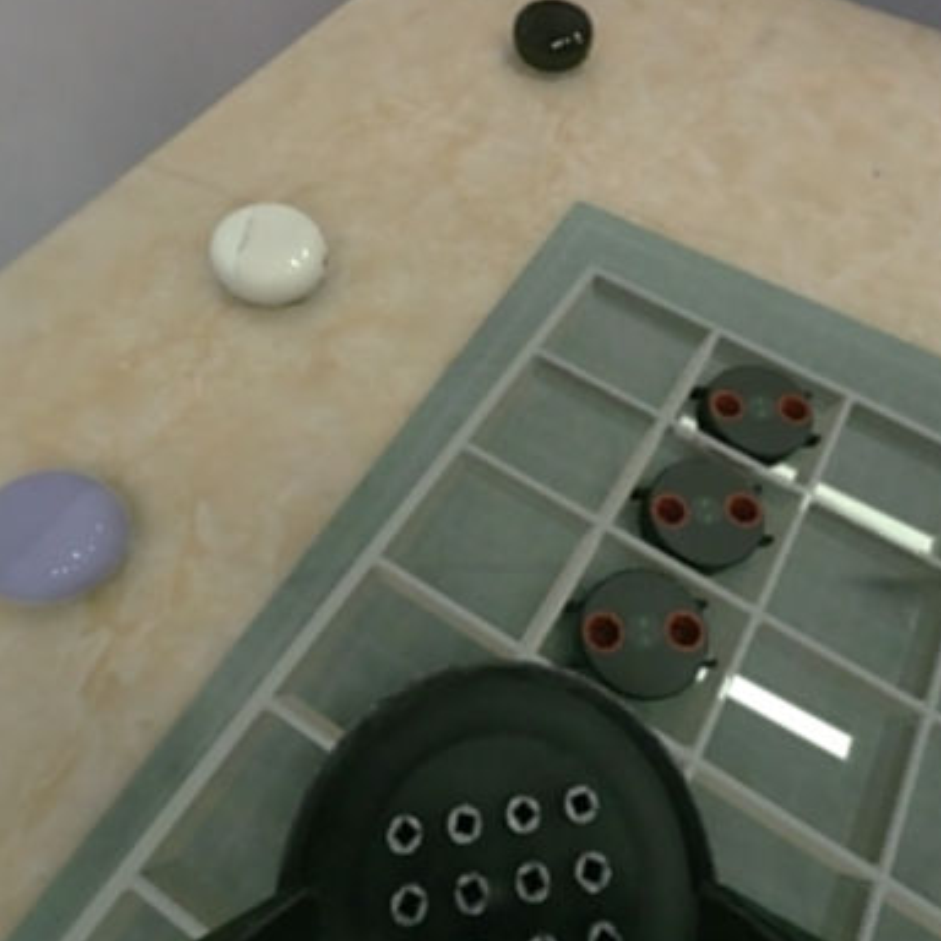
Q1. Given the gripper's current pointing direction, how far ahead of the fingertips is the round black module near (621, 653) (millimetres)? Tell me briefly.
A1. 69 millimetres more.

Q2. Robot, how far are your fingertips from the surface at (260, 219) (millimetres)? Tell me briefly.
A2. Looks like 271 millimetres.

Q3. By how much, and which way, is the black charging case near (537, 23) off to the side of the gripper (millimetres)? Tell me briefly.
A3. Estimate: 18 millimetres right.

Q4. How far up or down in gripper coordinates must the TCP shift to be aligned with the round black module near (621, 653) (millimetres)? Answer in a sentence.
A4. Shift 10 millimetres up.

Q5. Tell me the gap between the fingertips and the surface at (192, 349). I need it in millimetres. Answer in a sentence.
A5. That's about 243 millimetres.

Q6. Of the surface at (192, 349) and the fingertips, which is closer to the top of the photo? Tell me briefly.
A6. The surface at (192, 349) is closer to the top edge than the fingertips.

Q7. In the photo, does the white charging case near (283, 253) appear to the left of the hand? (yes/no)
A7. Yes

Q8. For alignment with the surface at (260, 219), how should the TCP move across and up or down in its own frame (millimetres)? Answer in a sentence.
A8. Move 111 millimetres left and 160 millimetres up.

